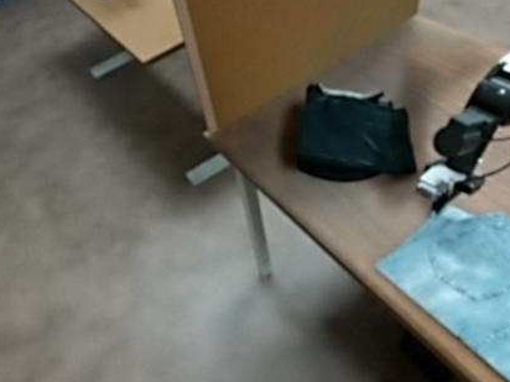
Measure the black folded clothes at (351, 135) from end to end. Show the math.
Physical size ≈ 29.0 cm
Edges: (294, 129), (412, 142)
Apparent size = √((412 - 294)² + (142 - 129)²) = 119 px
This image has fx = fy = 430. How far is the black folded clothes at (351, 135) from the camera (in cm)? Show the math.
Distance = focal length · physical size / apparent size = 430 · 29.0 / 119 = 104.8 cm
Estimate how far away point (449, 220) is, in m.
0.912
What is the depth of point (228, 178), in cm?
216.5
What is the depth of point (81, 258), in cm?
204.3
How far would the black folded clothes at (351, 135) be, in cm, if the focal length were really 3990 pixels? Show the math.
Distance = focal length · physical size / apparent size = 3990 · 29.0 / 119 = 972.4 cm
